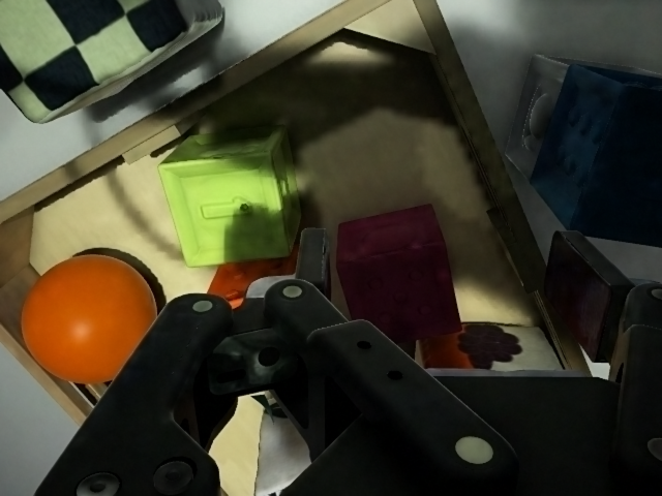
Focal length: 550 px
**Question:** Please compute the straight-line distance between the lime green cube located at (215, 195) and the orange fruit located at (111, 310). Answer in cm. Say it as you would aloud.
**Answer:** Nine centimetres.

**Question:** If you stretched a string from the point at (648, 125) straight to the dark magenta cube located at (378, 250), how long would it be? Answer in cm. Say it as you would aloud.
**Answer:** Thirteen centimetres.

**Question:** Who's closer to the camera, the point at (593, 347) or the lime green cube located at (215, 195)?
**Answer:** The point at (593, 347).

